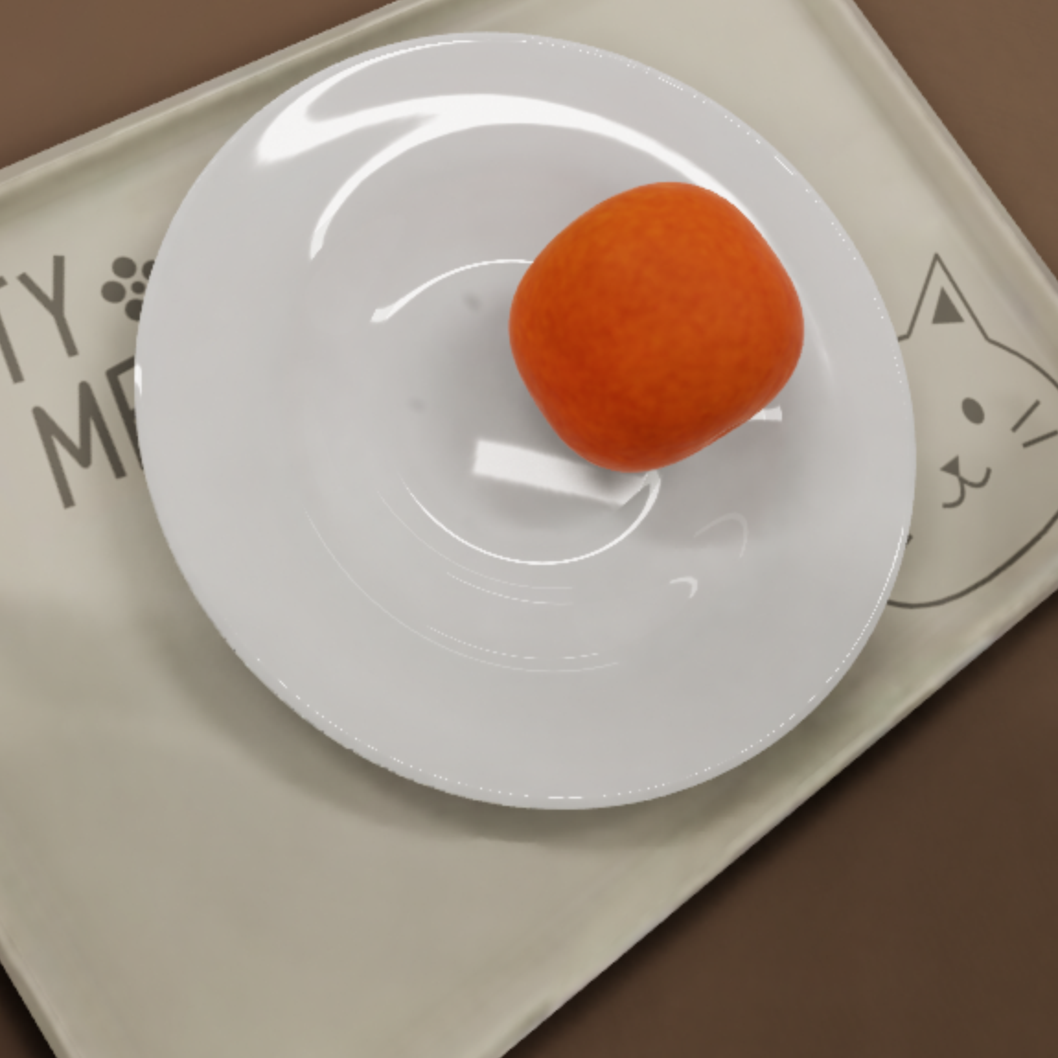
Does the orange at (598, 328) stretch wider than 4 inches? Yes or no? No
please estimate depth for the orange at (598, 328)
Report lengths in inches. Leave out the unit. 10.9
